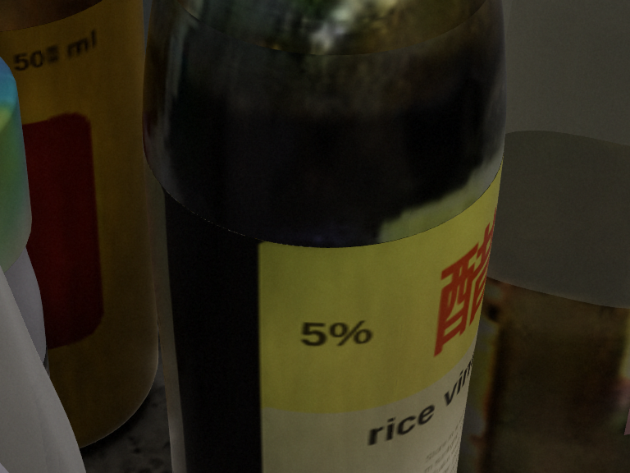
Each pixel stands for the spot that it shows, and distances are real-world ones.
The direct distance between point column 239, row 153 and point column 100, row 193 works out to 92 mm.
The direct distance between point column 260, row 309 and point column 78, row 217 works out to 79 mm.
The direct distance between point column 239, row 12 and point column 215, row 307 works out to 63 mm.
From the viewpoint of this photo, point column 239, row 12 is 305 mm away.
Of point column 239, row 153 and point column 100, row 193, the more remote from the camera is point column 100, row 193.
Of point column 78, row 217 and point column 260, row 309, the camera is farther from point column 78, row 217.
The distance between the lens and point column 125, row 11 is 384 mm.
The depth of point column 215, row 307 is 341 mm.
